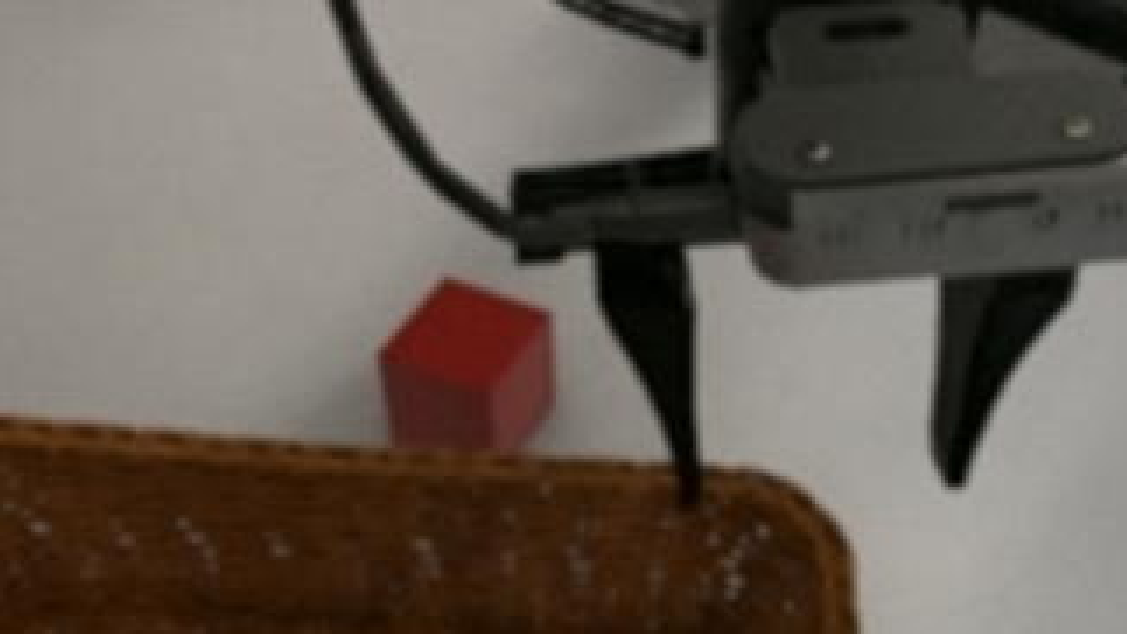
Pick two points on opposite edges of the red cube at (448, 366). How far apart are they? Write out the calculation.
True size ≈ 6.6 cm
Edges: (378, 366), (555, 366)
Apparent size = 555 - 378 = 177 px
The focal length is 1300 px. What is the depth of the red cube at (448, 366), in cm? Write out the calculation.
Distance = focal length * true size / apparent size = 1300 * 6.6 / 177 = 48.5 cm
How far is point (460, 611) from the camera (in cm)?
42.7
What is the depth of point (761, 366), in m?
0.525
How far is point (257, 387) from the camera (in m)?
0.505
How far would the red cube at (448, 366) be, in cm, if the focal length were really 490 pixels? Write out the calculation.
Distance = focal length * true size / apparent size = 490 * 6.6 / 177 = 18.3 cm
